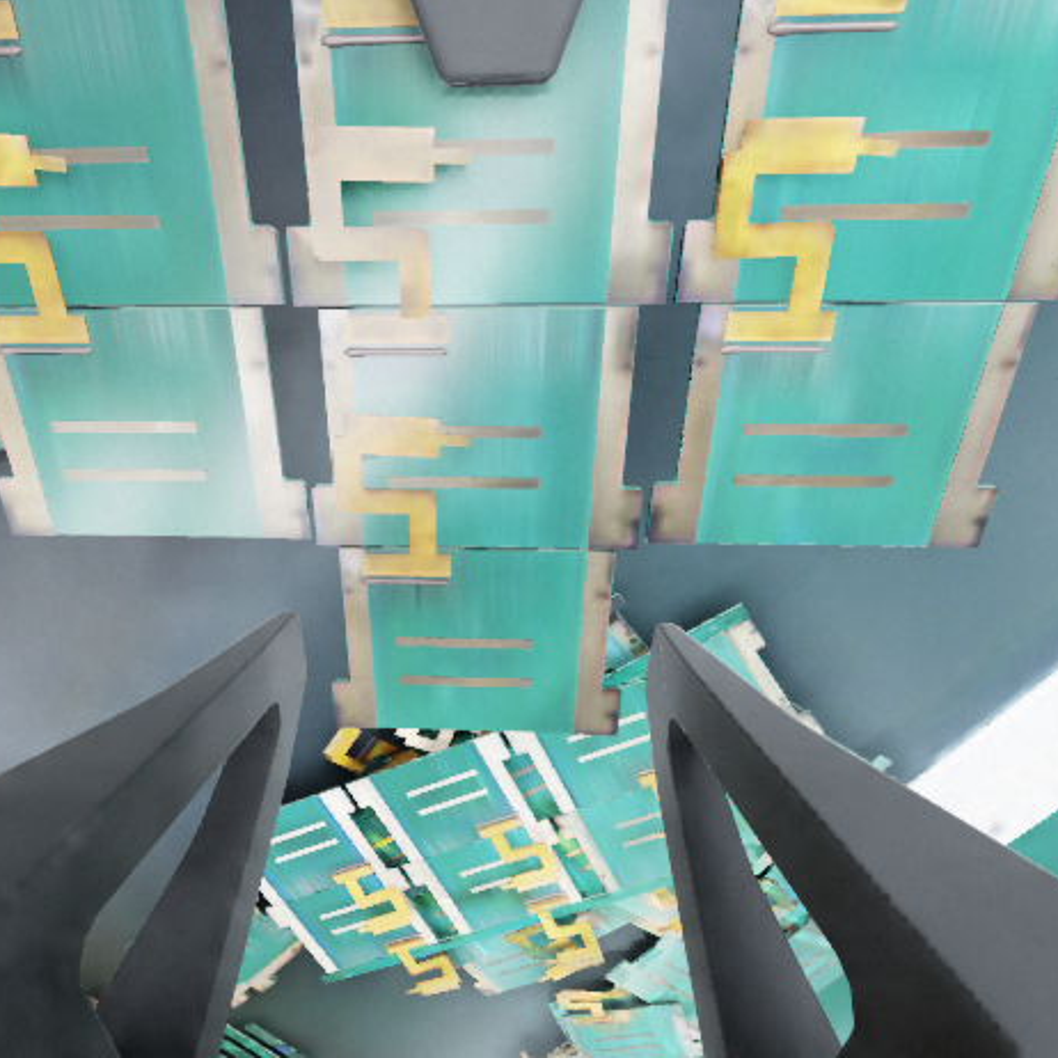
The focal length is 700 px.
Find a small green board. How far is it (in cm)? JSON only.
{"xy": [411, 614], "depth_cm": 12.3}
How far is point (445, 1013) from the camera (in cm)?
29.6
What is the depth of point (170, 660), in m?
0.23
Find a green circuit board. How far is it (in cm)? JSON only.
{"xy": [488, 816], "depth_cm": 22.6}
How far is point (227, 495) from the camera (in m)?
0.12
